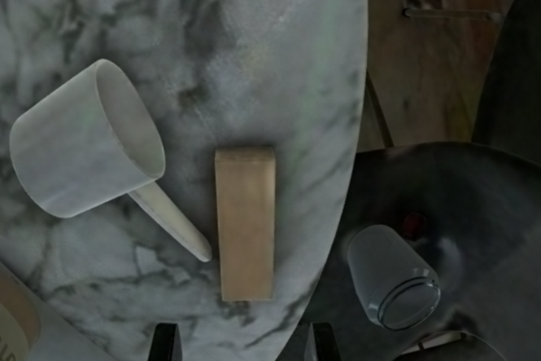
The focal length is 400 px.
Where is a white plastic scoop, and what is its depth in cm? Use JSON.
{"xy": [90, 147], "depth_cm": 12.4}
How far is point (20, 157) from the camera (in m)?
0.129
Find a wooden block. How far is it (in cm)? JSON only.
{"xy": [237, 167], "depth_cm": 16.1}
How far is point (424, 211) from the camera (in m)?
0.496
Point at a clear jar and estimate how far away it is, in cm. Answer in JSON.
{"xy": [386, 288], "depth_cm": 40.7}
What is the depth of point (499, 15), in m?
0.500
